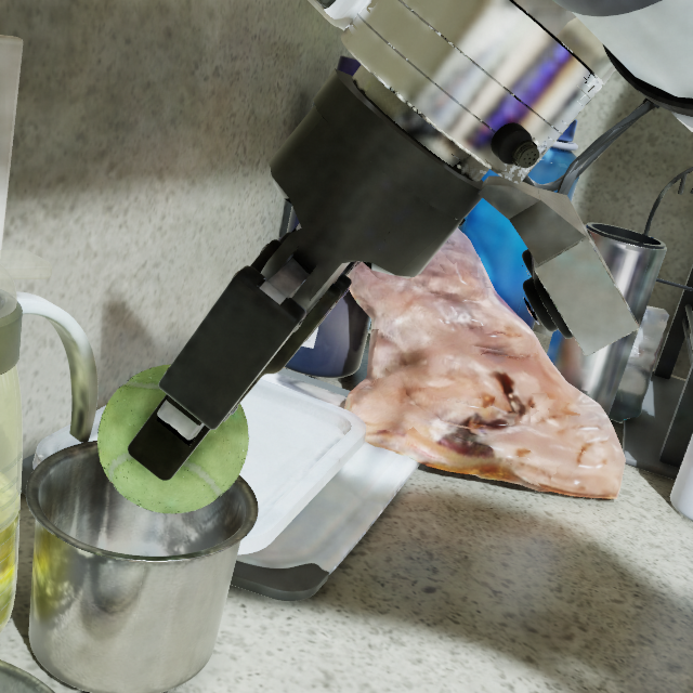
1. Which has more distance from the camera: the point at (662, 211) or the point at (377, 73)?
It would be the point at (662, 211).
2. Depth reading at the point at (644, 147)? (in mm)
The camera is 1049 mm from the point at (644, 147).
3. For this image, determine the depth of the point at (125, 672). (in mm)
Looks like 400 mm.
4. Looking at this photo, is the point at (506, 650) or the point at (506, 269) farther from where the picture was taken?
It would be the point at (506, 269).
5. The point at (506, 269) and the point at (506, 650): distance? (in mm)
Roughly 380 mm.
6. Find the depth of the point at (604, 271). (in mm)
Looks like 295 mm.
